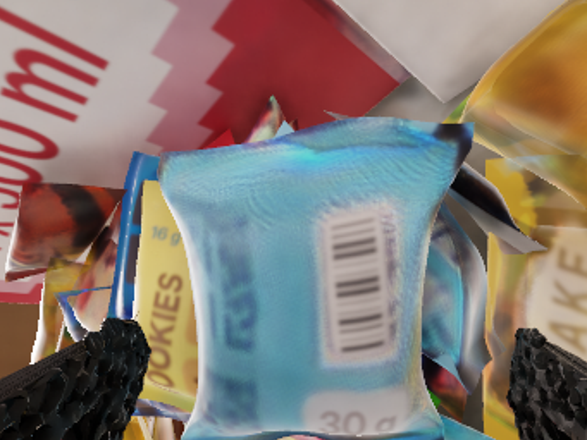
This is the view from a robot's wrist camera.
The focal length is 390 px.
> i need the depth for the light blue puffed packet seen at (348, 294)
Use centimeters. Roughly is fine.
9 centimetres.
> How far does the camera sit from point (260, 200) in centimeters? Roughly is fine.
10 centimetres.
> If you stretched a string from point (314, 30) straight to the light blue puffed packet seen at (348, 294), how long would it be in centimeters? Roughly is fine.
13 centimetres.
